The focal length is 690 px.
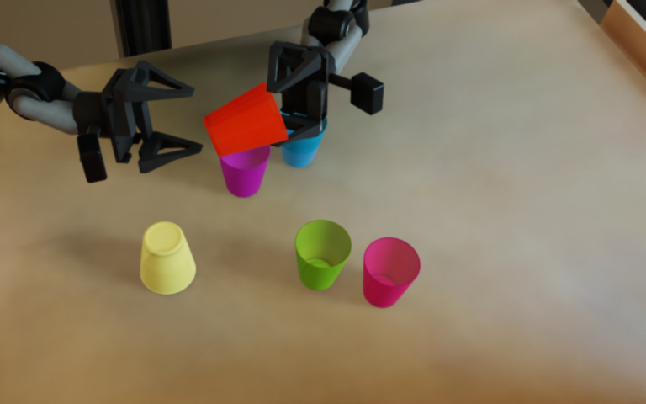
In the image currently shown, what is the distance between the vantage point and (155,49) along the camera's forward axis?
4.739 ft

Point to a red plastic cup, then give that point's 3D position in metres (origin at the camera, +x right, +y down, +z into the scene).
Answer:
[240,121], at (-0.099, -0.096, 0.818)

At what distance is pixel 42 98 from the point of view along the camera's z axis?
812 millimetres

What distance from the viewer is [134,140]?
887 mm

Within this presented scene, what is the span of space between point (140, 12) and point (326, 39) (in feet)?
1.84

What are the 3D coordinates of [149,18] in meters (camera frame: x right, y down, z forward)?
(-0.348, -0.369, 1.375)

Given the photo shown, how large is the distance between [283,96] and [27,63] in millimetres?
323

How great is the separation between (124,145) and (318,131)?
250 mm

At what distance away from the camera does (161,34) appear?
1.40m

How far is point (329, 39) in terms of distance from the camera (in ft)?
3.09

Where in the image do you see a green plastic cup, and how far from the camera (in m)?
[313, 245], 0.979 m

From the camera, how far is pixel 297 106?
939 mm

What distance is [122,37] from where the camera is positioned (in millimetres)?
1389

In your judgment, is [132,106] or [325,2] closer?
[132,106]

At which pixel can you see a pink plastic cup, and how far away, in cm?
(387,264), 98.0 cm

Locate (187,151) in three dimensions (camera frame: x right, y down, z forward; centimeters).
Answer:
(-16.9, -6.4, 85.9)

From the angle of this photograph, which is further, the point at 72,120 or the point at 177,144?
the point at 177,144

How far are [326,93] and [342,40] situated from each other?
86mm

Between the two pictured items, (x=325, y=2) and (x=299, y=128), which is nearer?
(x=299, y=128)

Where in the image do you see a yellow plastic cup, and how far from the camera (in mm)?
(162,252), 883 mm

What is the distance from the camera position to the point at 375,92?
0.87m
